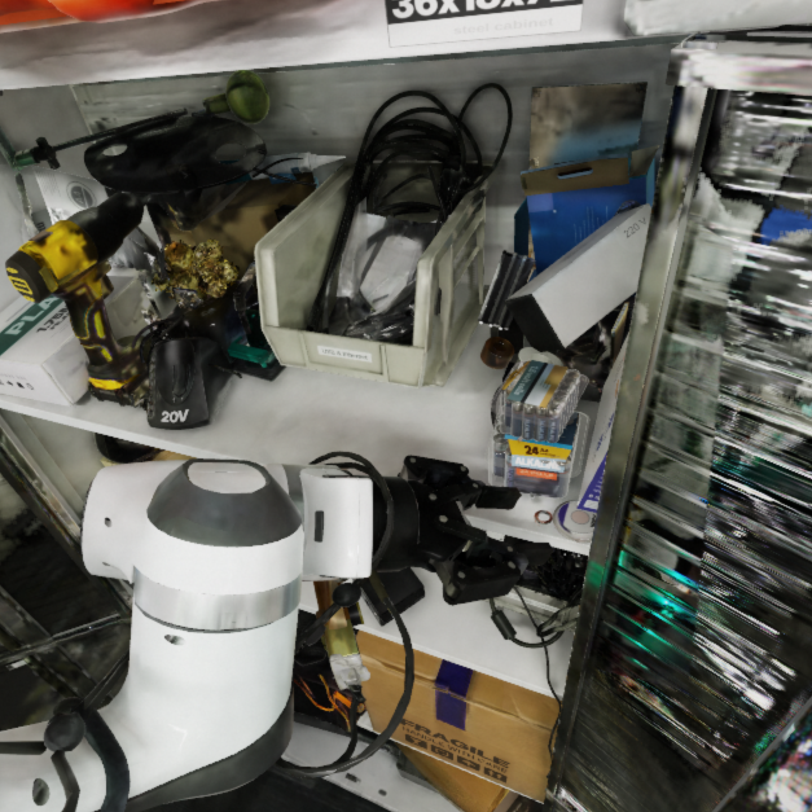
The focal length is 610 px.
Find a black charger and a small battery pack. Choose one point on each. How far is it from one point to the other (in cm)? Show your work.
Black charger: at (175, 387), depth ≈ 76.1 cm
Small battery pack: at (551, 402), depth ≈ 53.9 cm
Offset in the image plane ≈ 39.3 cm
Depth offset = 76.1 - 53.9 = 22.2 cm
Distance = √(offset in the image plane² + depth offset²) = √(39.3² + 22.2²) = 45.1 cm
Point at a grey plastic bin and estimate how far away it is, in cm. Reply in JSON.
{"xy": [280, 284], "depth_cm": 70.3}
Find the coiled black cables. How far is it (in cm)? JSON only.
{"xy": [455, 188], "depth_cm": 72.6}
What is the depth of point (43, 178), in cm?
86.9
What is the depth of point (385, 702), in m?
1.04
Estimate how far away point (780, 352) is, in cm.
29.2
